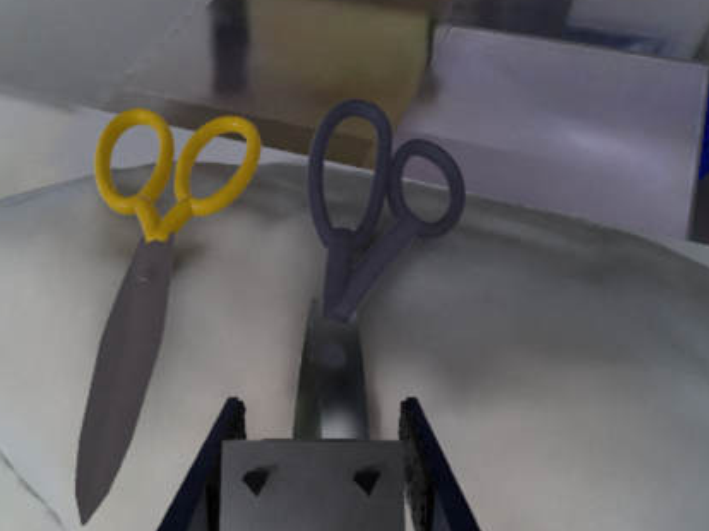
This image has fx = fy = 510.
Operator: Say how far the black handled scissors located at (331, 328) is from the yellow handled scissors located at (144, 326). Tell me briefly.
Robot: About 8.3 cm, straight-line.
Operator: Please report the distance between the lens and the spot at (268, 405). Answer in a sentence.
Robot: That's 22.0 cm.
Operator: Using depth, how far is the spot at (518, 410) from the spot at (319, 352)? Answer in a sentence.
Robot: It's about 8.8 cm.
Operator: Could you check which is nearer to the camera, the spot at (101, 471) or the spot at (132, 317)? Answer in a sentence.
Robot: The nearer one is the spot at (101, 471).
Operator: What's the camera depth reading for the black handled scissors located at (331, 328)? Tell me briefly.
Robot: Depth: 22.2 cm.
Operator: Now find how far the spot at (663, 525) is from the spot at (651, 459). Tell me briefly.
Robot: Around 2.3 cm.
